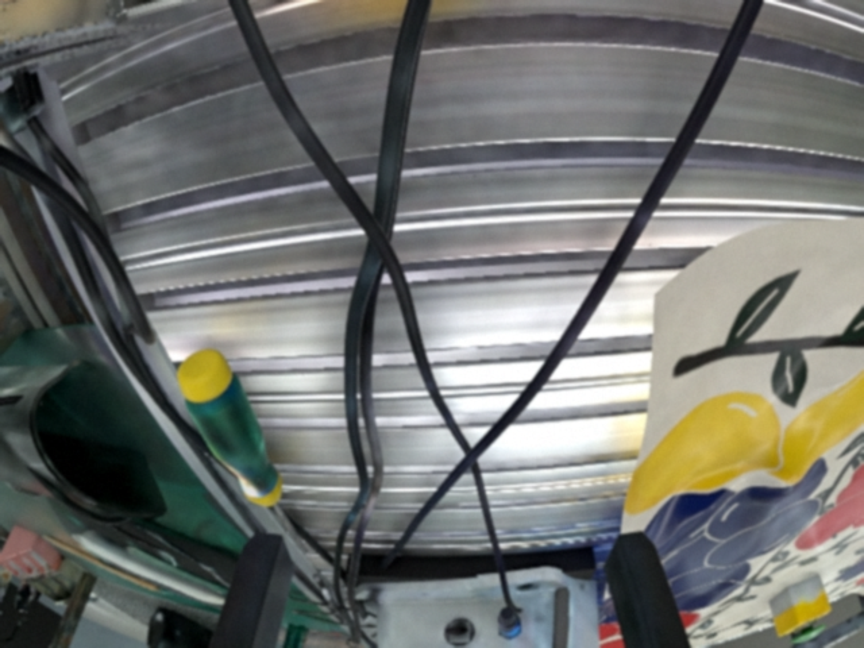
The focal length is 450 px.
Which way and how far, horizontally and vertically, to line the fingers up with the point at 818,259? A rough figure will do. Tell me briefly.
Answer: Move the gripper 16 centimeters to the right and 6 centimeters up.
To get the point at 749,220 straight ahead of the gripper, up or down in its camera view? Tell me briefly.
Answer: Move up in the image.
Is the point at 402,2 inside 6 centimeters of the manipulator's finger tips?
Answer: no
distance camera the point at 749,220
A rough figure will do. Tell me briefly.
Answer: Roughly 13 centimeters.
Is the gripper currently to the right of the point at 749,220, so that it must move left?
Answer: no
What's the remaining forward stroke to the point at 818,259? A rough figure will do. Tell me briefly.
Answer: 7 centimeters in the pointing direction.
